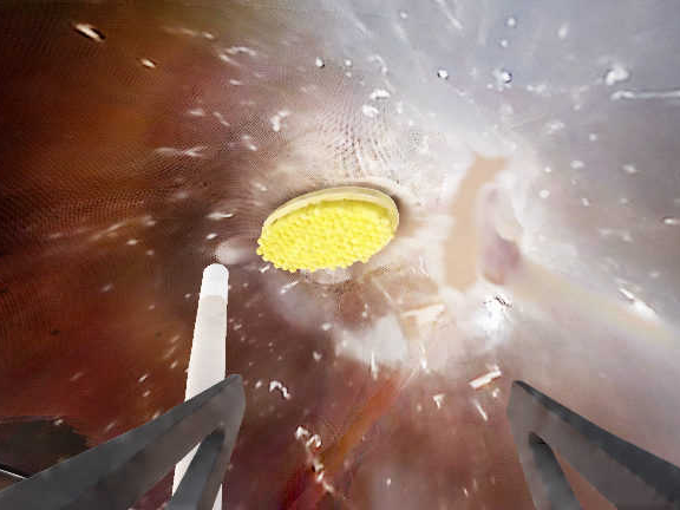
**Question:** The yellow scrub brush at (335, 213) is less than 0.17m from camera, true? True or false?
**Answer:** False

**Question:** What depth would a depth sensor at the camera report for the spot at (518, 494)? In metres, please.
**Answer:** 0.251m

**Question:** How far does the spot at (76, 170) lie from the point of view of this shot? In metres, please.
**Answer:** 0.221m

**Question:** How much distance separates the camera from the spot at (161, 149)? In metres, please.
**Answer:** 0.239m

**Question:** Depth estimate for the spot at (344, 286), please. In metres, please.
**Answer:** 0.350m

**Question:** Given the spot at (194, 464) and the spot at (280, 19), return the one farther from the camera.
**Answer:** The spot at (280, 19)

